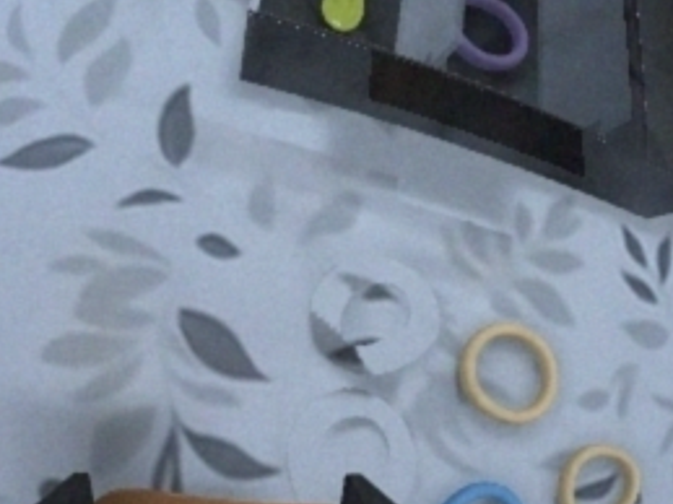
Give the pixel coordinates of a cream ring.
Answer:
(630, 497)

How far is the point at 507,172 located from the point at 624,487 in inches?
5.34

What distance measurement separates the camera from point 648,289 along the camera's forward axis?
0.859 ft

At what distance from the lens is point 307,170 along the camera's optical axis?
226mm

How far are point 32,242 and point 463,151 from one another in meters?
0.161

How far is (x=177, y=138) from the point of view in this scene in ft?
0.705

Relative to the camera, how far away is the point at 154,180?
0.209 meters

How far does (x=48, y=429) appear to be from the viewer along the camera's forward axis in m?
0.180

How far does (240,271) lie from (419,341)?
6.7 centimetres

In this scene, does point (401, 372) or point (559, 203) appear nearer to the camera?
point (401, 372)

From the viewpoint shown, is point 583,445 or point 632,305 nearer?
point 583,445

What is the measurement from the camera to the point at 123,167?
207 millimetres

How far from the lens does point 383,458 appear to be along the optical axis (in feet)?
0.688

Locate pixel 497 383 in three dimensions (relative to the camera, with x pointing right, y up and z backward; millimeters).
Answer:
(60, -47, -229)

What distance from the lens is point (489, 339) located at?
224 mm

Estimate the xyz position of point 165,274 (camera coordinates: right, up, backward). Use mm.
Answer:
(-55, -7, -203)

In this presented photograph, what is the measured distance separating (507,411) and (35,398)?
0.160m

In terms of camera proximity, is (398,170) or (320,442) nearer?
(320,442)
